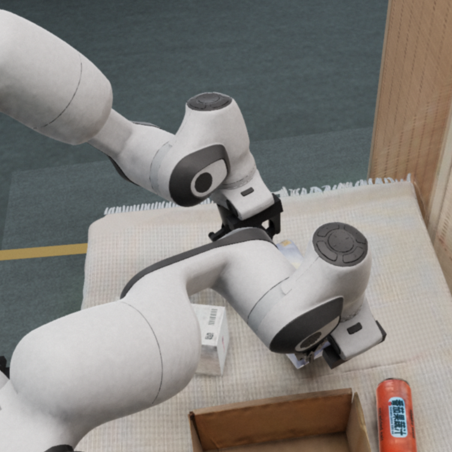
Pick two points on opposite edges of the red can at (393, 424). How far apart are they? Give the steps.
Actual size ≈ 5.8 cm
Edge pixels: (378, 426), (414, 423)
Apparent size = √((414 − 378)² + (426 − 423)²) = 36 px
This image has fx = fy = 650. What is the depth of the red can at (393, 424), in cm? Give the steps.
Distance from the camera = focal length × actual size / apparent size = 650 × 5.8 / 36 = 104.7 cm
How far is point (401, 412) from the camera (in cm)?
105.4
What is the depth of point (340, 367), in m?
1.180
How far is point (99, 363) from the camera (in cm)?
56.1
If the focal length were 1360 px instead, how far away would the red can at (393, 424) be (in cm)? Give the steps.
Distance from the camera = focal length × actual size / apparent size = 1360 × 5.8 / 36 = 219.1 cm
